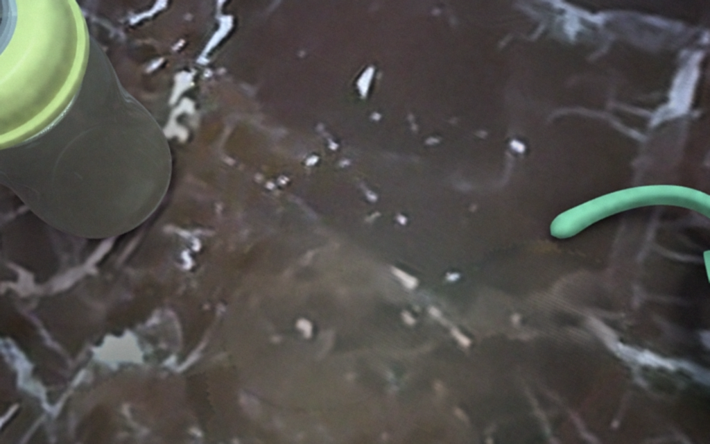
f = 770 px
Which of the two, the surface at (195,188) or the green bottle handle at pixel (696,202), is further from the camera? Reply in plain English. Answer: The surface at (195,188), it's more distant.
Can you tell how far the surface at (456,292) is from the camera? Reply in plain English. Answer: It's 32.1 cm away.
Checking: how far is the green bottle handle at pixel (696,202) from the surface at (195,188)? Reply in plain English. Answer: It's about 20.5 cm.
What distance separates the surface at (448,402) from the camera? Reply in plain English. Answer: The camera is 30.9 cm from the surface at (448,402).
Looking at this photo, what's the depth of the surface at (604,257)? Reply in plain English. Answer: Somewhere near 32.3 cm.
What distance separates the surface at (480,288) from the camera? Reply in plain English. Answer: It's 32.1 cm away.
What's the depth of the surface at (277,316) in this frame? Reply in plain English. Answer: Estimated at 32.1 cm.
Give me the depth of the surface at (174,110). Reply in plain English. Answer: Estimated at 35.0 cm.
